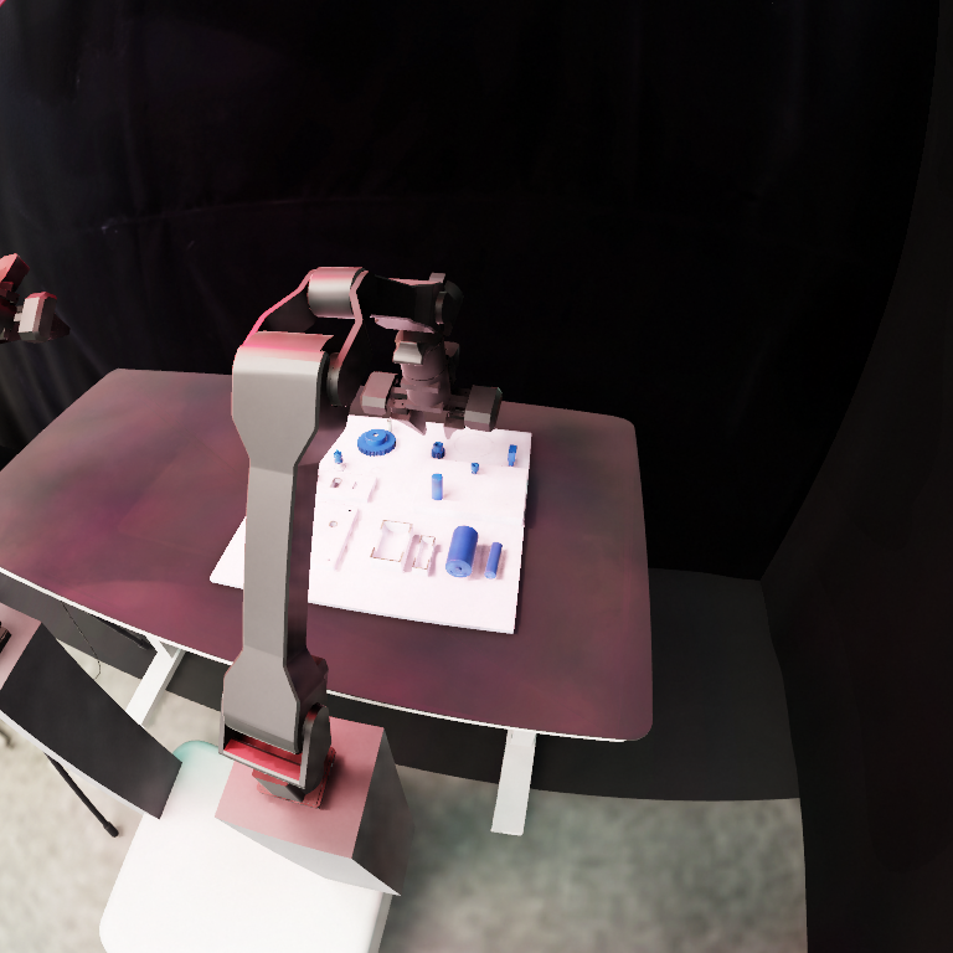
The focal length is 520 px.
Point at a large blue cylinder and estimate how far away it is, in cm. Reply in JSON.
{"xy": [459, 547], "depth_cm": 61.2}
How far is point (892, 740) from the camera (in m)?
0.699
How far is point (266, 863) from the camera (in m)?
0.723
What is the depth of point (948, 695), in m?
0.580
